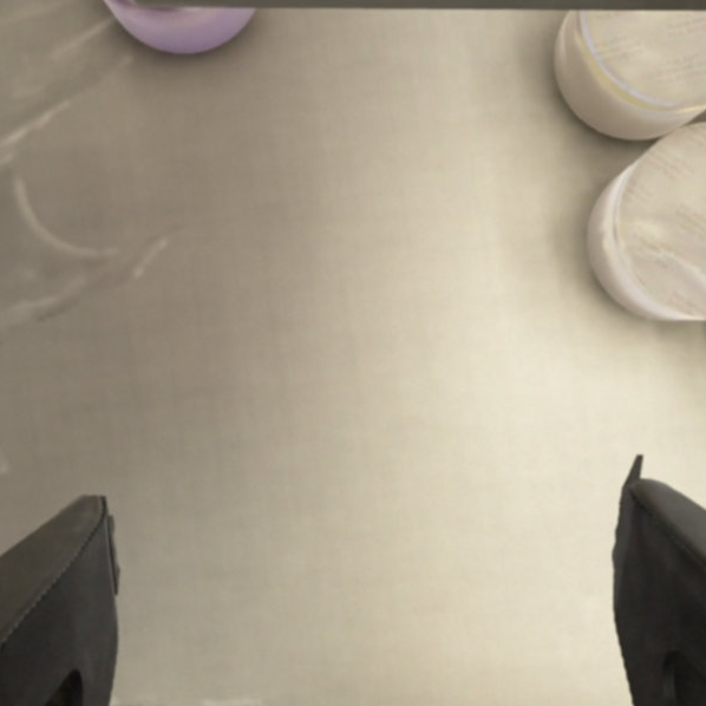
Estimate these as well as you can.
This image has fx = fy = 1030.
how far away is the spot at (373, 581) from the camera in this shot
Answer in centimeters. 40.4 cm.
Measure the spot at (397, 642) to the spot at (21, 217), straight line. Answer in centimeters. 22.4 cm.
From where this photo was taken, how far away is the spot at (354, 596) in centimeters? 40.4 cm.
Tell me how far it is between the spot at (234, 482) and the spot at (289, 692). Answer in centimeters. 8.5 cm.
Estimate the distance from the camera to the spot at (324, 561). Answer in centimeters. 40.4 cm.
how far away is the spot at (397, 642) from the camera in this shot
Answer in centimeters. 40.4 cm.
